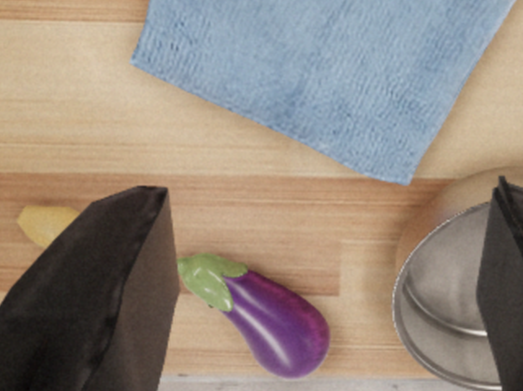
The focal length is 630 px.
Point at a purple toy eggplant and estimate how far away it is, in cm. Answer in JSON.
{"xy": [233, 289], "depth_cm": 25.5}
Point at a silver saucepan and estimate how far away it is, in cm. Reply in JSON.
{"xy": [455, 320], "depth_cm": 27.6}
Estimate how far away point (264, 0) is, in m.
0.202
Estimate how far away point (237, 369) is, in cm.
29.4
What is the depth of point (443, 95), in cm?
21.8
